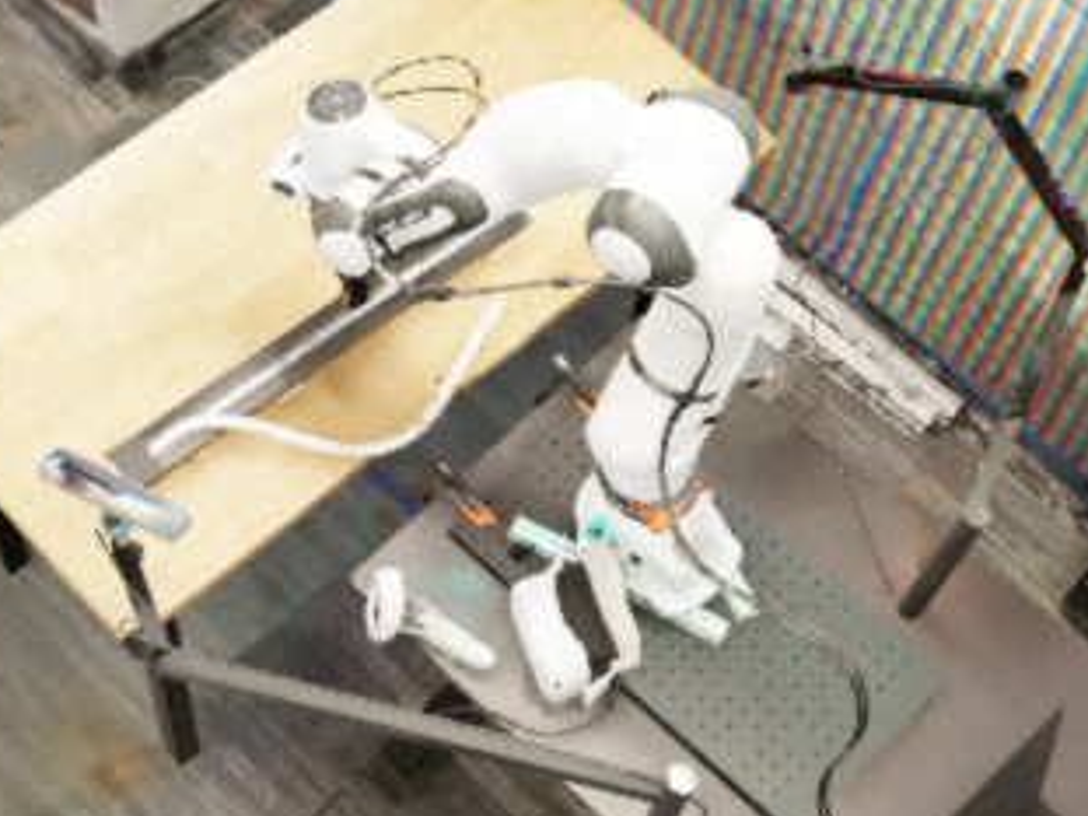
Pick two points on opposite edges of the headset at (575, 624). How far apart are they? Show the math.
True span ≈ 18.7 cm
Edges: (556, 555), (595, 696)
Span in the image = √((595 - 556)² + (696 - 555)²) = 146 px
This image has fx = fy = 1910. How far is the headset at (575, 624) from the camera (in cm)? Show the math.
Depth = focal length · true span / span in the image = 1910 · 18.7 / 146 = 244.6 cm
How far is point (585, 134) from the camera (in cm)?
184.8
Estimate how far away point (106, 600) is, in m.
2.451
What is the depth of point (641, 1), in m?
3.295
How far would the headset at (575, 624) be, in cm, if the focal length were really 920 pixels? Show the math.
Depth = focal length · true span / span in the image = 920 · 18.7 / 146 = 117.8 cm
